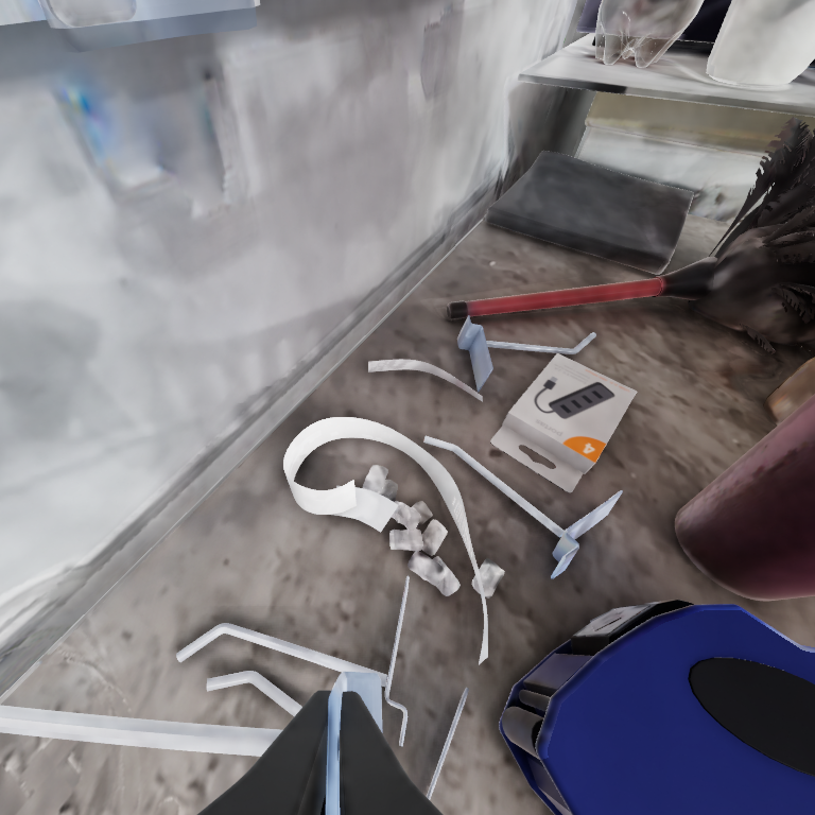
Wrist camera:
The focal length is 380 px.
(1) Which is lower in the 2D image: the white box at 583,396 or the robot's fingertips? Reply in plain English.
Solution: In the 2D image, the robot's fingertips appear lower than the white box at 583,396.
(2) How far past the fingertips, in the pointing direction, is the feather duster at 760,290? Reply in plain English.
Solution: Around 9 inches to go.
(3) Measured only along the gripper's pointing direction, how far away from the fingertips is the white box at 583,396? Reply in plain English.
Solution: I'd say 7 inches.
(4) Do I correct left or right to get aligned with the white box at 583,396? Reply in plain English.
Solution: Going by the photo, right.
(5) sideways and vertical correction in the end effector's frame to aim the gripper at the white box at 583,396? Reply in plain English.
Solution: You'd move 7 inches to the right and 3 inches up.
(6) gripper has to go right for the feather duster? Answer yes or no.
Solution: Yes.
